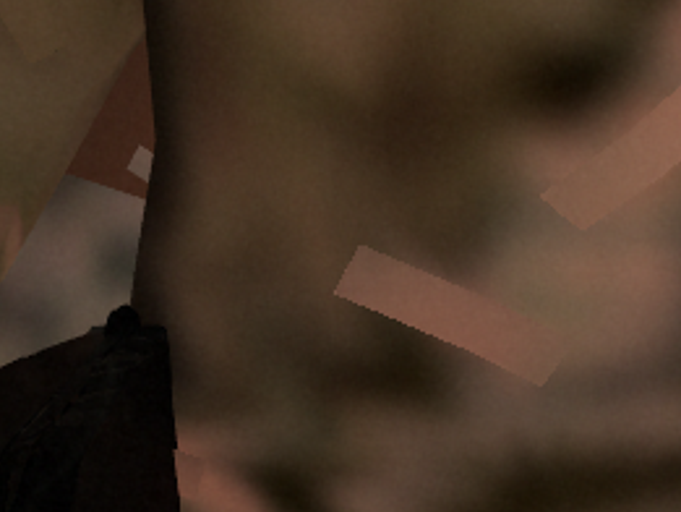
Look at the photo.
Operator: How far off is the spot at pixel (186, 82) from whoever took this picture (millimetres)?
Robot: Roughly 98 mm.
Operator: camera to the spot at pixel (512, 92) distance pls
Give it in millimetres.
Robot: Roughly 91 mm.
Operator: Estimate the camera's range to the spot at pixel (536, 30). Give it in millimetres.
Robot: Roughly 91 mm.
Operator: Please tell me the depth of the spot at pixel (275, 152) as seen from the camera. Give it in millimetres.
Robot: Roughly 95 mm.
Operator: how far away is the spot at pixel (186, 82) from the spot at pixel (536, 30)
Give it in millimetres.
Robot: Roughly 21 mm.
Operator: How far away from the viewer does the spot at pixel (262, 71) sit (millimetres)?
Robot: Roughly 95 mm.
